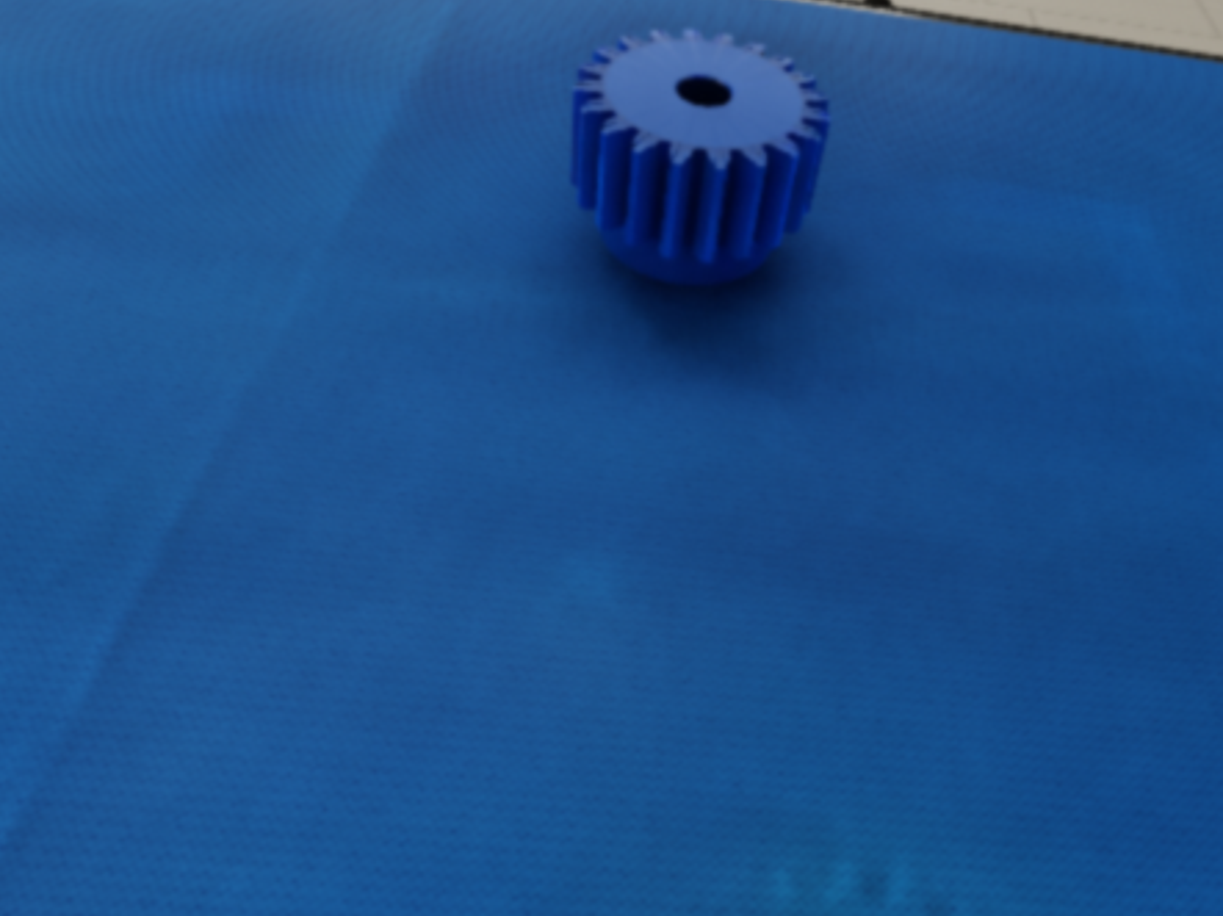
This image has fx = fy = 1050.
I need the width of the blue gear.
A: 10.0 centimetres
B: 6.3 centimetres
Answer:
B
